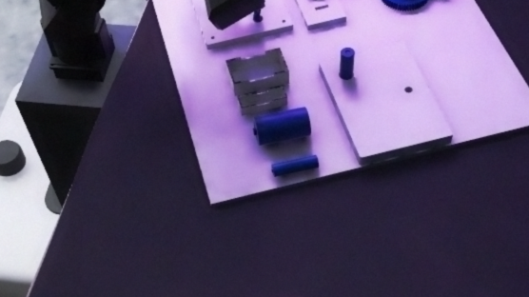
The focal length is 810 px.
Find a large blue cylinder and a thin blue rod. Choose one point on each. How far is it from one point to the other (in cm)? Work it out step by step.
Large blue cylinder: at (272, 122), depth ≈ 88.1 cm
Thin blue rod: at (295, 165), depth ≈ 87.0 cm
Offset across the image ≈ 5.3 cm
Depth offset = 88.1 - 87.0 = 1.1 cm
Straight-line distance = √(offset across the image² + depth offset²) = √(5.3² + 1.1²) = 5.4 cm
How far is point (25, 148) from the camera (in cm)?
165.4
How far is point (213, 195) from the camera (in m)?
0.873
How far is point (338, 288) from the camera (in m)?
0.806
